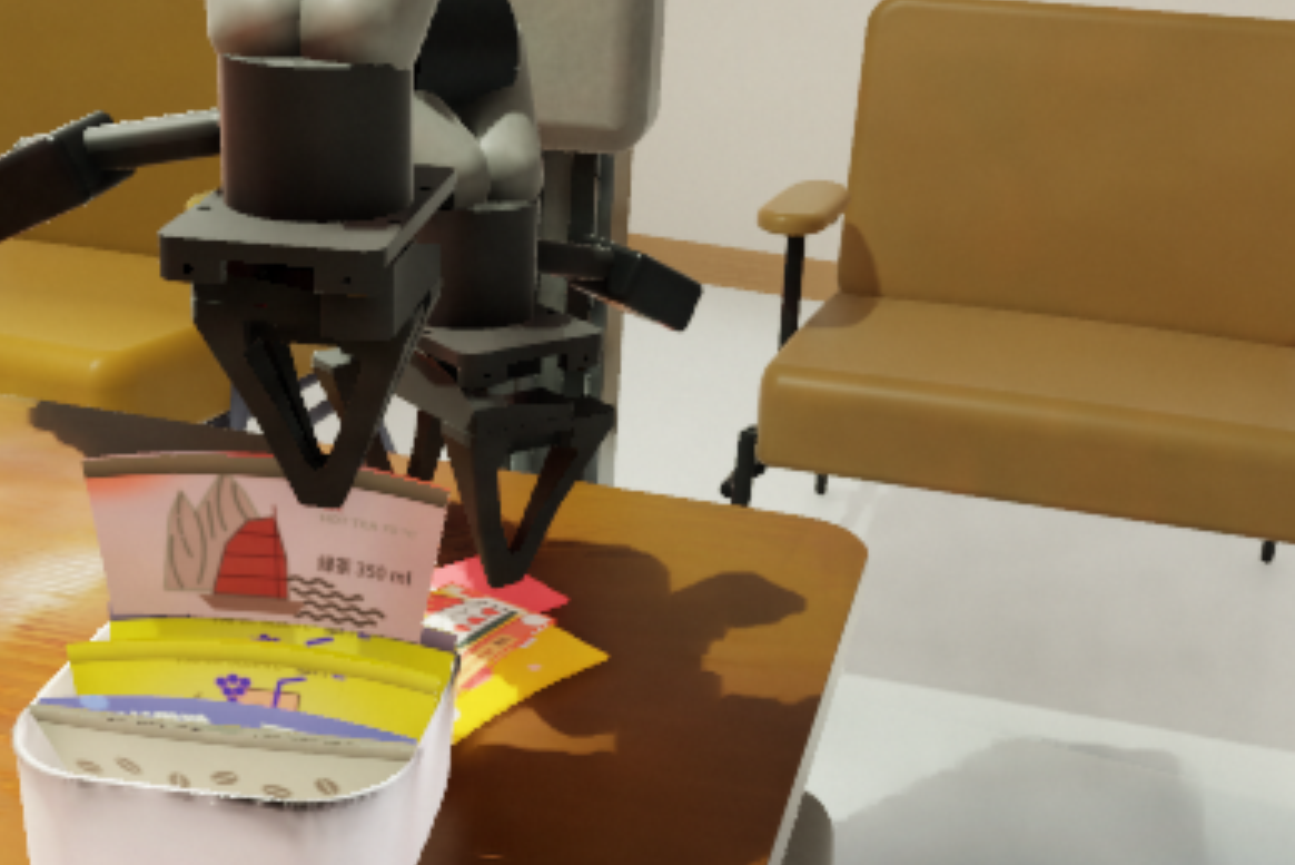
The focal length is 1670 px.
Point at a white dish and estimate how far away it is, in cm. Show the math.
Position in the image: (205, 833)
Opposite edges: (26, 843), (447, 787)
Apparent size = √((447 − 26)² + (843 − 787)²) = 425 px
True size ≈ 13.0 cm
Distance = focal length × true size / apparent size = 1670 × 13.0 / 425 = 51.1 cm
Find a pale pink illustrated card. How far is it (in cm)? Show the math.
Position in the image: (258, 532)
Opposite edges: (93, 524), (436, 556)
Apparent size = √((436 − 93)² + (556 − 524)²) = 344 px
True size ≈ 11.4 cm
Distance = focal length × true size / apparent size = 1670 × 11.4 / 344 = 55.3 cm
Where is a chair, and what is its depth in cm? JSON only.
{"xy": [1163, 318], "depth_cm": 207.6}
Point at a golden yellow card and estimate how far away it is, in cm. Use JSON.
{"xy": [502, 693], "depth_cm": 64.2}
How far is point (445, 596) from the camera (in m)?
0.714
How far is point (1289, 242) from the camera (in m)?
2.036
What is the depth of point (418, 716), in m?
0.542
